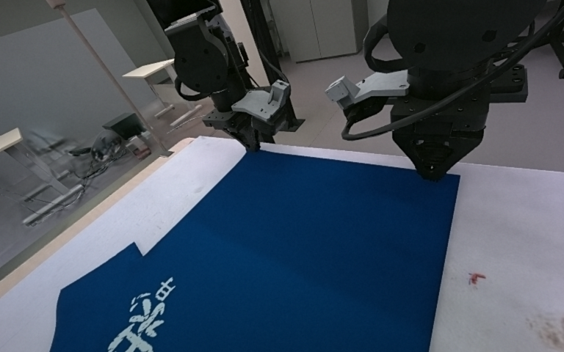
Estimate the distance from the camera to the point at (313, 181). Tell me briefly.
329 mm, roughly.

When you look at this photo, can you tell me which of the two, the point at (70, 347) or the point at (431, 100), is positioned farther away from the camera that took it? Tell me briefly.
The point at (70, 347) sits farther back.

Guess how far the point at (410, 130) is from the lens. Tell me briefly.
I'd estimate 208 mm.

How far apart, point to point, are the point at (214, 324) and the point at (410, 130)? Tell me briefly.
Roughly 257 mm.

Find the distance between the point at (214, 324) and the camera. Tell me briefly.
Looks like 224 mm.

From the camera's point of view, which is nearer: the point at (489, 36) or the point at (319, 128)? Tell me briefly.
The point at (489, 36) sits closer.

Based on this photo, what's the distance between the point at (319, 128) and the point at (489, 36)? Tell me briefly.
roughly 1678 mm

